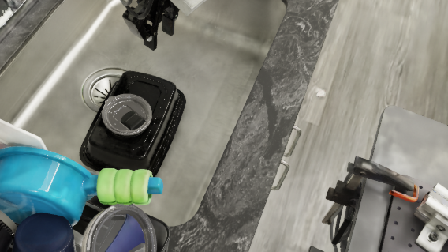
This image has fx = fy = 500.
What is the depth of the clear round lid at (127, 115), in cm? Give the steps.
Actual size: about 8.8 cm
Endpoints: (101, 115), (152, 115)
Size in the image = 152 - 101 = 51 px
Distance from the camera = focal length * actual size / size in the image = 500 * 8.8 / 51 = 86.3 cm
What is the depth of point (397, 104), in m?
1.95
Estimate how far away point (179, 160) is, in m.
0.93
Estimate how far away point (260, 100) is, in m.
0.84
